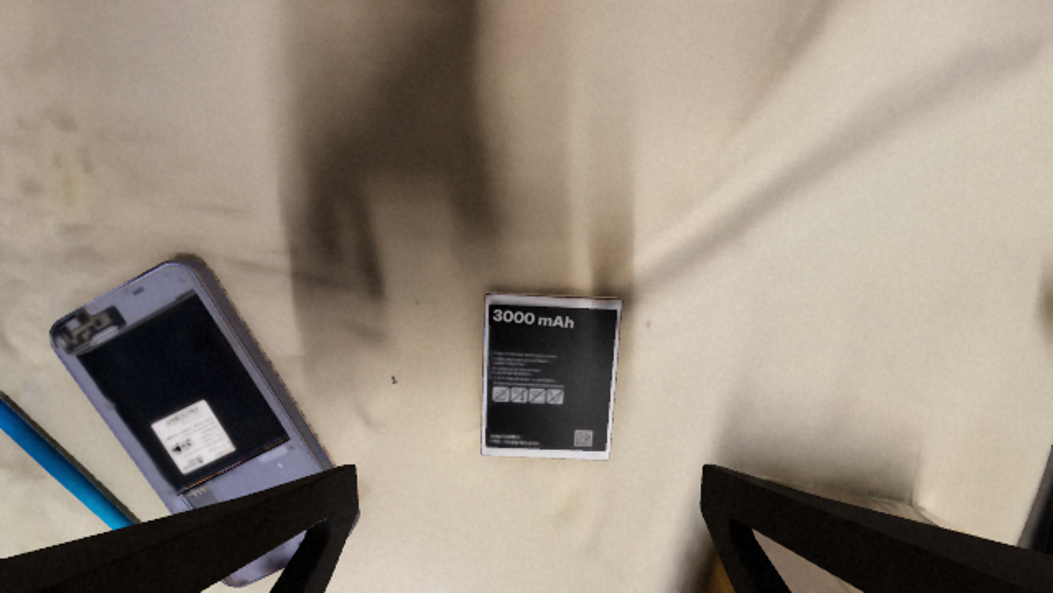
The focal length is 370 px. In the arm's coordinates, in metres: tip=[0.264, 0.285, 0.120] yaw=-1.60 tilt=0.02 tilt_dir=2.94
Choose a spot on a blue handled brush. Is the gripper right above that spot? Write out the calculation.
Blue handled brush: at (35, 440)
Going straight down, the gripper lands at: (528, 387)
Error right in the image ≈ -0.237 m
Error up in the image ≈ -0.027 m
Image right, in the arm's axes = (cos(yaw), sin(yaw)) = (cos(-1.60), sin(-1.60)) = (-0.029, -1.000)
Image up, in the arm's axes = (-sin(yaw), cos(yaw)) = (1.000, -0.029)
Move = error right · image right + error up · image up = -0.237 · (-0.029, -1.000) + (-0.027) · (1.000, -0.029) = (-0.020, 0.238) m
Target = tip + move = (0.264, 0.285) + (-0.020, 0.238) = (0.244, 0.523) m
Distance to move = √((-0.020)² + 0.238²) = 0.239 m
Lined up (within 0.02 m)? 0.239 ≥ 0.02, so no
